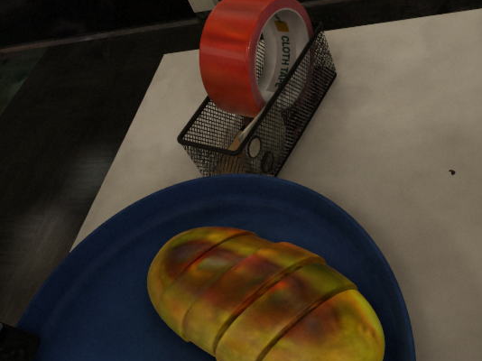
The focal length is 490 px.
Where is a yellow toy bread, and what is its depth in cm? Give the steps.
Position in the image: (206, 275)
Opposite edges: (147, 275), (384, 346)
Apparent size = sqrt((384 - 147)^2 + (346 - 275)^2) = 247 px
Real size: about 14.5 cm
Distance from the camera = focal length * real size / apparent size = 490 * 14.5 / 247 = 28.8 cm
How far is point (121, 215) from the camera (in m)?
0.343
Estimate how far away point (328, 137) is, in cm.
41.4
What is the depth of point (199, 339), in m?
0.268
